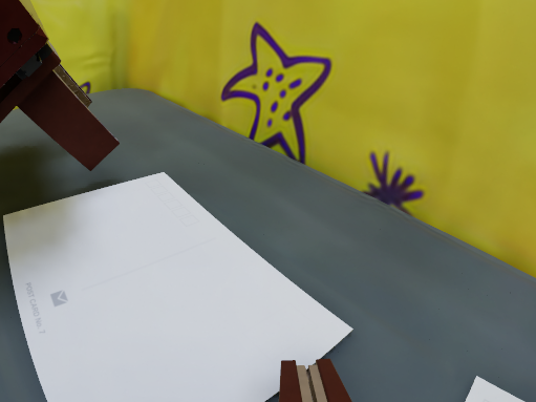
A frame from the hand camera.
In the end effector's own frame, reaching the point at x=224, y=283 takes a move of 2.6 centimeters to the left, 1.6 centimeters up and 5.3 centimeters forward.
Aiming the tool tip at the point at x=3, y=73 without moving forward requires 9.8 centimeters to the left and 9.0 centimeters up.
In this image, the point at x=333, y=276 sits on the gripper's right.
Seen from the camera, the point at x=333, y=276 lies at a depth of 13.5 centimeters.
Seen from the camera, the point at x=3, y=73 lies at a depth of 8.5 centimeters.
